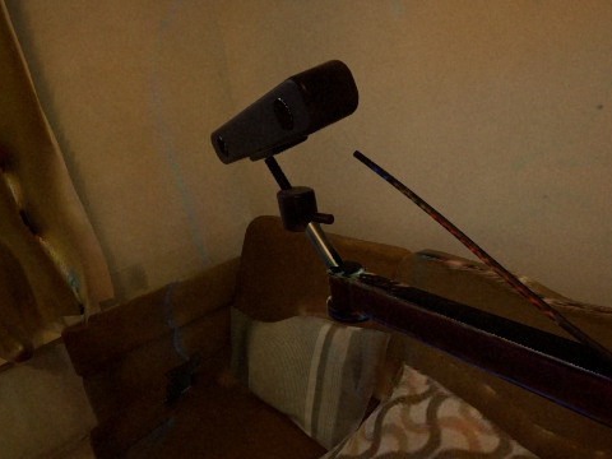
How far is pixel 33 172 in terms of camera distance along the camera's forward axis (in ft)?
3.556

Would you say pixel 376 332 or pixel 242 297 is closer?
pixel 376 332

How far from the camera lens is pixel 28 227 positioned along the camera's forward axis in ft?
3.248

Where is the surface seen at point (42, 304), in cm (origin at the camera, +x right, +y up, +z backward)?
(-83.5, -23.6, -115.4)

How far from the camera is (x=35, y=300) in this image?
3.805ft

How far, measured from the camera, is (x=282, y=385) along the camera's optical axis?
43.12 inches

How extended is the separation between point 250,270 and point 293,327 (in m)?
0.379

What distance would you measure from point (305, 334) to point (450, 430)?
46.7 cm

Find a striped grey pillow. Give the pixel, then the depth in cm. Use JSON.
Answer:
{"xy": [319, 386], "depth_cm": 99.9}

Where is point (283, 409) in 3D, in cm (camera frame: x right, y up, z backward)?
(-6.6, -51.6, -108.4)

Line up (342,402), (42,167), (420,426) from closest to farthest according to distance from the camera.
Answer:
1. (420,426)
2. (342,402)
3. (42,167)

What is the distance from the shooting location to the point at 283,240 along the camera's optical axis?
137.0 cm

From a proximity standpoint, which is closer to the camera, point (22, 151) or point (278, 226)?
point (22, 151)

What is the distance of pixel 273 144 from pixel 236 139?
5.7 centimetres

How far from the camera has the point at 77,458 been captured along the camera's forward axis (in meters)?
1.489

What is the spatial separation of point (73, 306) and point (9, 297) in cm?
18.4

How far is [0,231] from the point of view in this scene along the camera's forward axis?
0.991 meters

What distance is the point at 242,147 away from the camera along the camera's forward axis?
27.5cm
